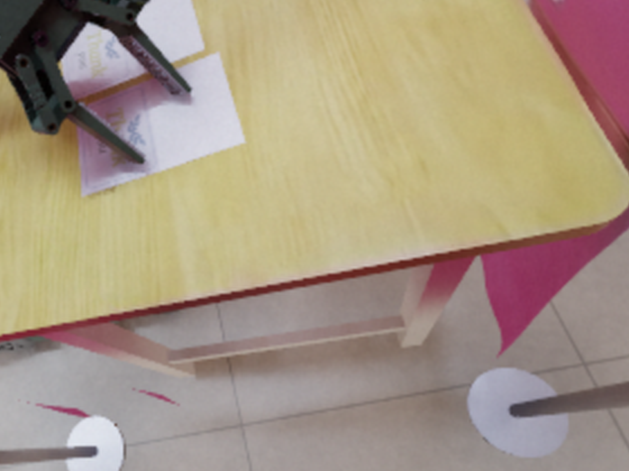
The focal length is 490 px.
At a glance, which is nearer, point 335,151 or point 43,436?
point 335,151

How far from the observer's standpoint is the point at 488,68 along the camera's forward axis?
0.374 metres

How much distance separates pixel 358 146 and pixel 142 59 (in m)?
0.175

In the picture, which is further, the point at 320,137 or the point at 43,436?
the point at 43,436

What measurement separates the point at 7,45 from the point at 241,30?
206 mm

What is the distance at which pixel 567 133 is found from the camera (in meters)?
0.354

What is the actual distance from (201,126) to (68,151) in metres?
0.124

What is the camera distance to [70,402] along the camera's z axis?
3.375ft

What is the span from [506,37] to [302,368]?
0.786 m

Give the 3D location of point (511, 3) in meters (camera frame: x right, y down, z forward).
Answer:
(0.126, -0.164, 0.391)

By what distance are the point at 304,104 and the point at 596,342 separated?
0.843 m

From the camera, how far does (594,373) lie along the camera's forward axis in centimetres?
101.7

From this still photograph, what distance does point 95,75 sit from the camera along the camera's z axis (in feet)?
1.340

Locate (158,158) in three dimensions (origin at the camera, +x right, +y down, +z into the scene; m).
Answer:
(-0.126, -0.062, 0.371)

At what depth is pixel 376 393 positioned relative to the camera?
101.6cm

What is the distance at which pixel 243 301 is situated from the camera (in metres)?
1.089

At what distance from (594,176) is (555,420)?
0.752 m

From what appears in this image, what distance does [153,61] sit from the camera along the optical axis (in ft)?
1.139

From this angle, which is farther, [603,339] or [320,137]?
[603,339]

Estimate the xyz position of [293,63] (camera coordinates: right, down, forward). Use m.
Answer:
(-0.021, -0.137, 0.392)

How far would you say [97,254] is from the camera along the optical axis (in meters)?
0.347
